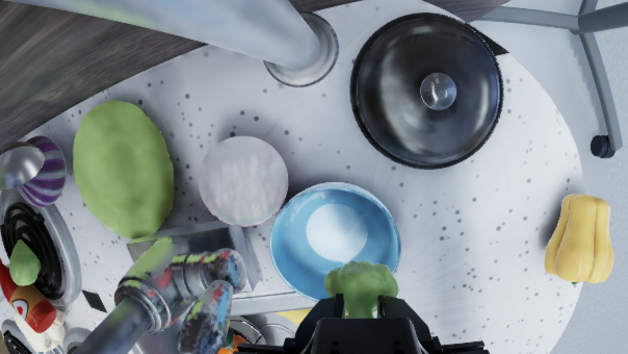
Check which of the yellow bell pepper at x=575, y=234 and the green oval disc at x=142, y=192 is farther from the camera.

The green oval disc.

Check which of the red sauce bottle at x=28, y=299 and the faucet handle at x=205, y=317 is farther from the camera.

The red sauce bottle.

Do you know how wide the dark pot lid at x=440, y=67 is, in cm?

9.3cm.

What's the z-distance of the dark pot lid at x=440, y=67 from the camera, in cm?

17.5cm.

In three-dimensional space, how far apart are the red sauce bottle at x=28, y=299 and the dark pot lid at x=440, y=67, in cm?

40.0cm.

